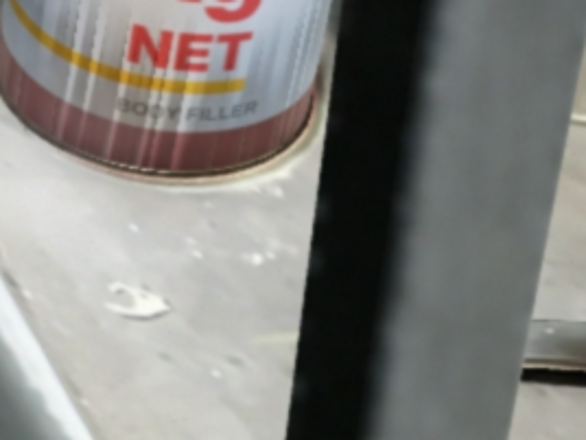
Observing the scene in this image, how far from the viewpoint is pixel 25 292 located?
88.8cm

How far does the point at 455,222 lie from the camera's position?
41.3 cm

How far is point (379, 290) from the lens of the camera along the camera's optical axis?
0.419m

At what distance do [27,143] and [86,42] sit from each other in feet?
0.150

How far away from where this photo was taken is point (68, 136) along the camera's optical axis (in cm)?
94.4

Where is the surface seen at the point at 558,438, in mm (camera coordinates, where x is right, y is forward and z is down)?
(79, 877, 65)

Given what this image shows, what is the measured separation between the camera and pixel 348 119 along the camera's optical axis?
417 mm

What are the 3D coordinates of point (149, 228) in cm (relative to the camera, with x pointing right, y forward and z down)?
(-4.5, 92.3, 0.3)

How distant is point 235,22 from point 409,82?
520 mm

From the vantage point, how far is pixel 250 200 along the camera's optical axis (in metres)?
0.944

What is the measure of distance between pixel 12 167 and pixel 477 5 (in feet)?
1.835

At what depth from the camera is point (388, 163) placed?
408mm

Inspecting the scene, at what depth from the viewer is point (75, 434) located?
0.641 meters

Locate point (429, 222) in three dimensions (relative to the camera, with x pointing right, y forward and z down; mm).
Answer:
(19, 411, 0)

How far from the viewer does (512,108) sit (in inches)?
15.90
